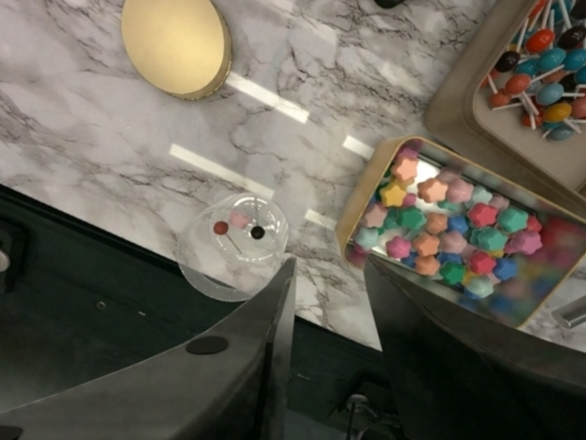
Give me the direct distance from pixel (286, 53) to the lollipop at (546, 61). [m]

Just about 0.204 metres.

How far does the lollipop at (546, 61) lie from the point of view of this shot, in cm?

I'd estimate 12.5 centimetres.

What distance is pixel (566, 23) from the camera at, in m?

The camera is 0.119 metres from pixel (566, 23).

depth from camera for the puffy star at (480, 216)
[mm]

Around 166 millimetres.

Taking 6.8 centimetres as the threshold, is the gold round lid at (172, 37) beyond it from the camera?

yes

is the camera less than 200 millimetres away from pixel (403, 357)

yes

